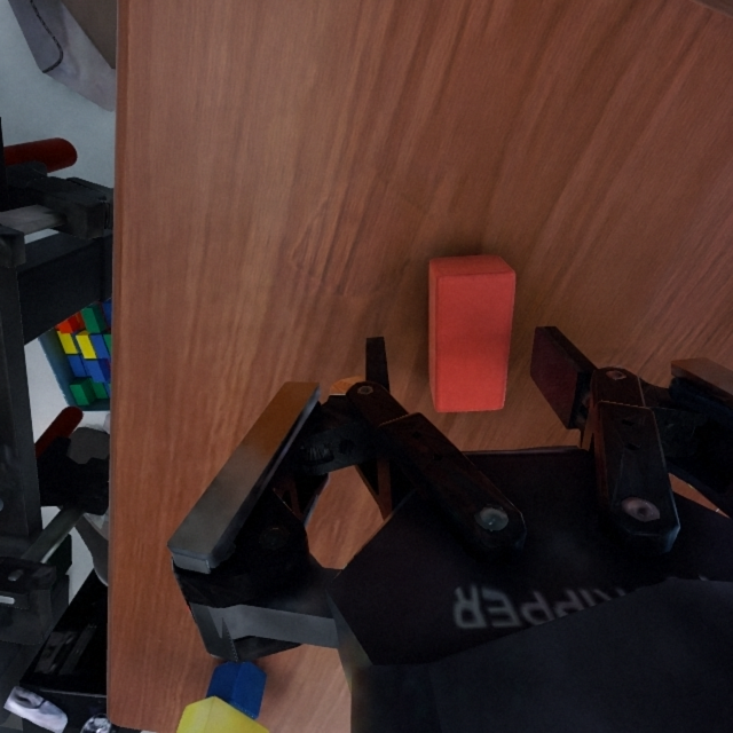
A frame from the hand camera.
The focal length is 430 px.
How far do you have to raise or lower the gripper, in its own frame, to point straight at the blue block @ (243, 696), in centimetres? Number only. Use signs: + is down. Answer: 28.5
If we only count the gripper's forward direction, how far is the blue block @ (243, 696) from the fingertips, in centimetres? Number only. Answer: 0.9
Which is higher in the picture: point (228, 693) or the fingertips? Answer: the fingertips
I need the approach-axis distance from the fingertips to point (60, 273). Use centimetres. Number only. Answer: 26.2
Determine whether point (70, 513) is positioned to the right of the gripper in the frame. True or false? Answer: false
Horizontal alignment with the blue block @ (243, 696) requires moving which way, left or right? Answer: left
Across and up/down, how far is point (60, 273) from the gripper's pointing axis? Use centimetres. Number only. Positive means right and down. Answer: -33.7, 4.4
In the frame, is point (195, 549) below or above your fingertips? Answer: below
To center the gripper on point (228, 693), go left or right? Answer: left
